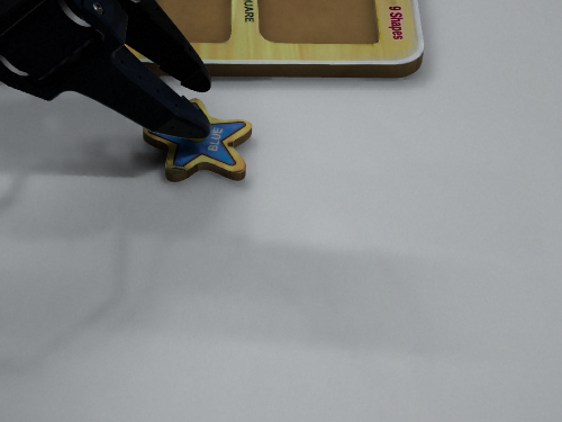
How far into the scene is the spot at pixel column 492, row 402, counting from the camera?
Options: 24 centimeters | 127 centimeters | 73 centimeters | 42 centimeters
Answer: 73 centimeters
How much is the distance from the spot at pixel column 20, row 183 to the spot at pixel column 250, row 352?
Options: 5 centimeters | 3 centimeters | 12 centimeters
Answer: 12 centimeters
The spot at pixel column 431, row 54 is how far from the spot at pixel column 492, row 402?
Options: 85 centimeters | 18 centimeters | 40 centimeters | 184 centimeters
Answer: 18 centimeters
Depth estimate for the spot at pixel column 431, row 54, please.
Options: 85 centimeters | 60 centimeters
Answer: 85 centimeters
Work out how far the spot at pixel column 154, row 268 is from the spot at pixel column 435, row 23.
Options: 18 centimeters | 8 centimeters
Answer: 18 centimeters
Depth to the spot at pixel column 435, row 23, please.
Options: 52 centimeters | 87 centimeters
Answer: 87 centimeters
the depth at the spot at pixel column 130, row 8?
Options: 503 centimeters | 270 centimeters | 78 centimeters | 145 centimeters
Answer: 78 centimeters
